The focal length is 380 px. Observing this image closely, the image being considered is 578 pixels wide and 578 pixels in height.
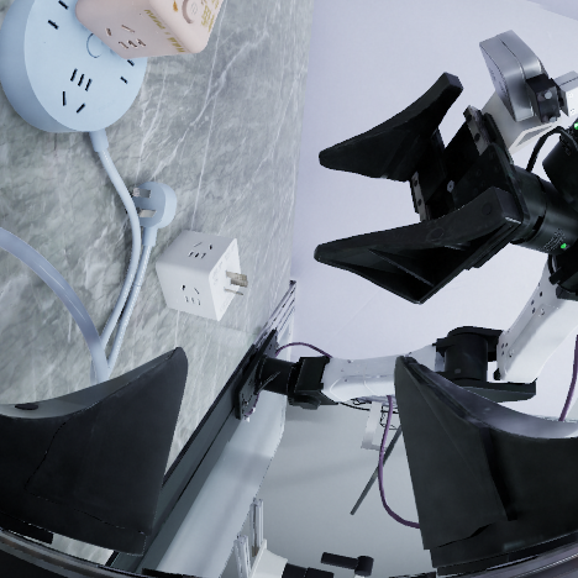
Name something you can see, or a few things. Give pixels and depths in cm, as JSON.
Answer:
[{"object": "light blue plug", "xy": [157, 213], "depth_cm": 26.8}, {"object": "light blue round power socket", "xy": [35, 30], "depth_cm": 11.7}, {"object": "pink cube socket", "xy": [154, 10], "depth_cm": 12.8}, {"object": "white cube plug", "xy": [204, 284], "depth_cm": 31.9}]

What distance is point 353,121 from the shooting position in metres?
0.726

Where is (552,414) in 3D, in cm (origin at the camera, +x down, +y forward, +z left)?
(39.1, 88.1, -77.2)

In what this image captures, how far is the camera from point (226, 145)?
1.347ft

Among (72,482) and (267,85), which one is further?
(267,85)

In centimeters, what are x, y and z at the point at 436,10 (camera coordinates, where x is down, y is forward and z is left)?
(-55.6, 56.5, -29.4)

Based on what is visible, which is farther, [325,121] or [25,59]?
[325,121]

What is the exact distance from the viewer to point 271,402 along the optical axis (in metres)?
0.892

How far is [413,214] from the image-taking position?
0.775m

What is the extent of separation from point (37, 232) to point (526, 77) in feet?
0.953

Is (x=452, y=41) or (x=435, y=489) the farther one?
(x=452, y=41)

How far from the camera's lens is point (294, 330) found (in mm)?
995

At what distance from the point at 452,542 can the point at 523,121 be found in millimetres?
212

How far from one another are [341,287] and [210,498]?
1.835ft

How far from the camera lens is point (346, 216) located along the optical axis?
0.824 metres

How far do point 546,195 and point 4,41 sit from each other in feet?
1.132

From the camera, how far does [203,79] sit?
0.323 metres

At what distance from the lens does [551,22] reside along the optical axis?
1.624ft
